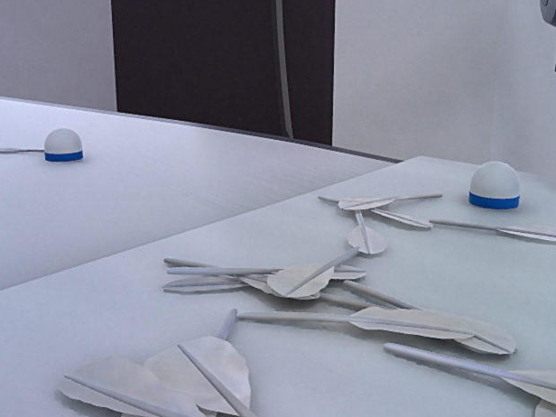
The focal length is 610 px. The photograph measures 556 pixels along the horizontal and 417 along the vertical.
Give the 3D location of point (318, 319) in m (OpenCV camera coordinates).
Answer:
(0.013, 0.034, 0.192)

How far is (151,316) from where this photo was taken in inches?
8.00

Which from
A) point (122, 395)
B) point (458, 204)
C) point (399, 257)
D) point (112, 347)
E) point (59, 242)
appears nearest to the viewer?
point (122, 395)

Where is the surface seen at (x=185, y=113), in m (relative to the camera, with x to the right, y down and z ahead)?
(-0.149, -0.154, 0.993)

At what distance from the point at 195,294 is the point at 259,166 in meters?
0.235

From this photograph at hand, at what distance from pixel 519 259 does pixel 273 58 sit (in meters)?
0.656

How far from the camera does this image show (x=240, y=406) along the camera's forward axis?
0.147 metres

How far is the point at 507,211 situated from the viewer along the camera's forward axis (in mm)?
319

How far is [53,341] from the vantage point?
18.8 cm

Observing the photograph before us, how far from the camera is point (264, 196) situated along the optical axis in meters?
0.364

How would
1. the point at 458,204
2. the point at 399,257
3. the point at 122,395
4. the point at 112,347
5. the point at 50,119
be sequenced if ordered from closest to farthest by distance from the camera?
the point at 122,395, the point at 112,347, the point at 399,257, the point at 458,204, the point at 50,119

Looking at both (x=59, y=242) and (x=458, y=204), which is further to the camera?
(x=458, y=204)

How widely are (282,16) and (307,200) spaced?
21.70 inches

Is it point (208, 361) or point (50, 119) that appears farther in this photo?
point (50, 119)

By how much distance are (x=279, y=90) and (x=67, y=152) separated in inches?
17.58

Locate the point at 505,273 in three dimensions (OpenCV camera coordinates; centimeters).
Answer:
(8.8, 2.5, 23.6)

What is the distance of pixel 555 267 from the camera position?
9.52 inches

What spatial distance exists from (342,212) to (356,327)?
0.128 metres

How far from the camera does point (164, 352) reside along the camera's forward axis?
0.174 metres

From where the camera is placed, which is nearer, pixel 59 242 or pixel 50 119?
pixel 59 242

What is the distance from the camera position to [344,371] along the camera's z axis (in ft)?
0.557

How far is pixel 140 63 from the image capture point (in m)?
1.039

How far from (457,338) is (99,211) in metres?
0.218
